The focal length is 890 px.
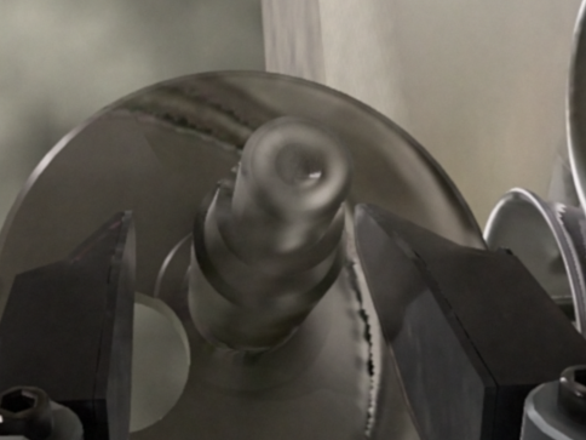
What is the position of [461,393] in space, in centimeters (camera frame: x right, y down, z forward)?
(1.7, 1.7, 9.3)

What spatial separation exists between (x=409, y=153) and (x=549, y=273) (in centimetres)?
67.6

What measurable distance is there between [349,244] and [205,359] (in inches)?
1.42

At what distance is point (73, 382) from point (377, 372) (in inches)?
3.66

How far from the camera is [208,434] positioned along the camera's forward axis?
0.531 ft

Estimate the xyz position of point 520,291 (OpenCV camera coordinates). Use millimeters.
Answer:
(25, 8, 103)

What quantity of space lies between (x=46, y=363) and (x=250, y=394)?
80mm

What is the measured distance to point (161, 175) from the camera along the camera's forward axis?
6.84 inches

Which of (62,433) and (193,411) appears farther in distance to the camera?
(193,411)

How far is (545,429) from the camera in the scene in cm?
7.9

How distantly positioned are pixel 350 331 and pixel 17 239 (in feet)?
0.214

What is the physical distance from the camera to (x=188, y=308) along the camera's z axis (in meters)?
0.162

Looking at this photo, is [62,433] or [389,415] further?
[389,415]

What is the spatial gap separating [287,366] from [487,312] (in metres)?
0.070

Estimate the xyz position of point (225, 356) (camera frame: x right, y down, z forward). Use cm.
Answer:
(-1.2, 2.4, 16.1)

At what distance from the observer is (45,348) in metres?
0.089

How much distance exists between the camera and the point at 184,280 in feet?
0.539

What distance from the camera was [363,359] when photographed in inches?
6.66

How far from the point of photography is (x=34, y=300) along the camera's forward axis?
0.321ft

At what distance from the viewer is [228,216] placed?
108mm
